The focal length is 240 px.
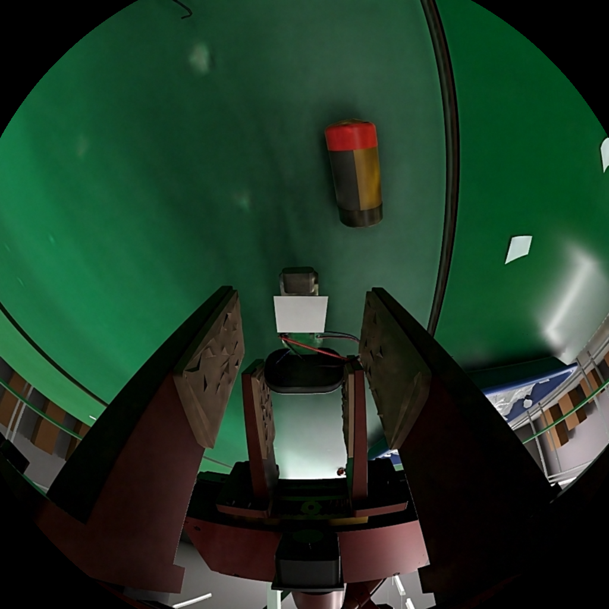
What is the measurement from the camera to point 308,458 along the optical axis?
414 mm

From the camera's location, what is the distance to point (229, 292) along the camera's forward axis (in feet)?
0.214

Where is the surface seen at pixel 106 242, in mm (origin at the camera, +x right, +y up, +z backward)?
(-99, 31, -88)

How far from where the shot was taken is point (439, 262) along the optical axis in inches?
4.11

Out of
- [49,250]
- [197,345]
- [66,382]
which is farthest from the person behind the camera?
[66,382]

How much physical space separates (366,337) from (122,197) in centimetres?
11.2

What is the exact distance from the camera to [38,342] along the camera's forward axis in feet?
0.502

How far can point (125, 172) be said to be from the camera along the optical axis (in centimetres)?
6.8

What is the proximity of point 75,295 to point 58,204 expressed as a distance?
0.068 meters

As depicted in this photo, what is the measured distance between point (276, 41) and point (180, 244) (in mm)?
90

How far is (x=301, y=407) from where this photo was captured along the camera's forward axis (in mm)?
214

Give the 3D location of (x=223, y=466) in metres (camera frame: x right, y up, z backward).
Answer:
(-0.216, -0.435, -0.514)

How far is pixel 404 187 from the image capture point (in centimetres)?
8.0

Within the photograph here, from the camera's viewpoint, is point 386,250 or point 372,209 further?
point 386,250

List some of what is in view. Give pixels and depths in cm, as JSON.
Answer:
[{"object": "blue tray", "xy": [486, 380], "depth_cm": 16.0}, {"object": "white paper scrap", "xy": [521, 247], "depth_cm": 9.0}, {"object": "battery", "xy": [357, 207], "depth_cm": 7.1}]

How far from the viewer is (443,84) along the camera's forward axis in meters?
0.050

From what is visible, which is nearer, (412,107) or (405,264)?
(412,107)

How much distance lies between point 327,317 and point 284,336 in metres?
0.044
